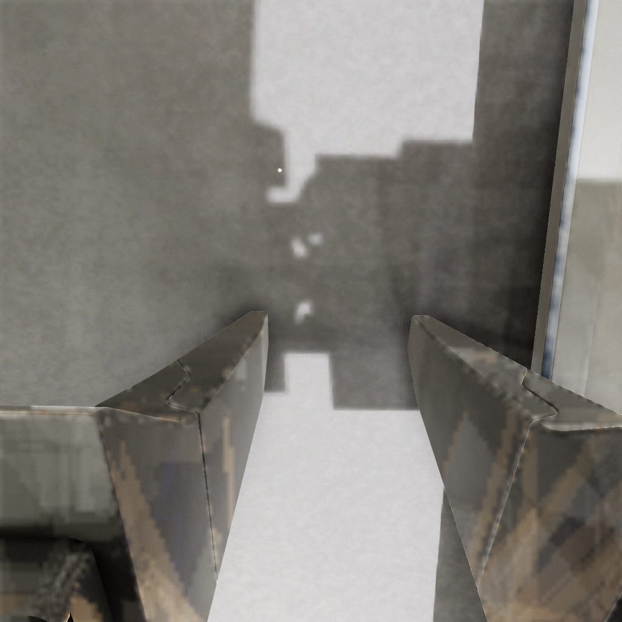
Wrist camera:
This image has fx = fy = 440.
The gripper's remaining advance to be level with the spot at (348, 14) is 2.4 cm.
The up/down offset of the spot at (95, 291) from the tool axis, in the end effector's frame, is 0.9 cm up.
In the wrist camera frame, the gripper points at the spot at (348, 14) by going up.
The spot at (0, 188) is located 9.0 cm from the end effector's fingertips.
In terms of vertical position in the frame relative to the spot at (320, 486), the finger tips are further up.
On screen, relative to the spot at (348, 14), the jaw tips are lower.
